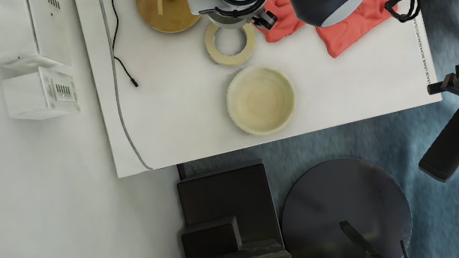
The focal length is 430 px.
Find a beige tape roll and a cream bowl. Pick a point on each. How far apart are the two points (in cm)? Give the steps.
Beige tape roll: pixel (211, 45), depth ≈ 96.6 cm
Cream bowl: pixel (256, 99), depth ≈ 98.8 cm
Gap in the image plane ≈ 15.7 cm
Depth gap = 98.8 - 96.6 = 2.2 cm
Distance = √(gap in the image plane² + depth gap²) = √(15.7² + 2.2²) = 15.9 cm
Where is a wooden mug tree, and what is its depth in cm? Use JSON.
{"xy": [163, 4], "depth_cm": 98.2}
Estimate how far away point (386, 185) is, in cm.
172.7
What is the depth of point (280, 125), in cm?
94.6
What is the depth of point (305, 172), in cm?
174.6
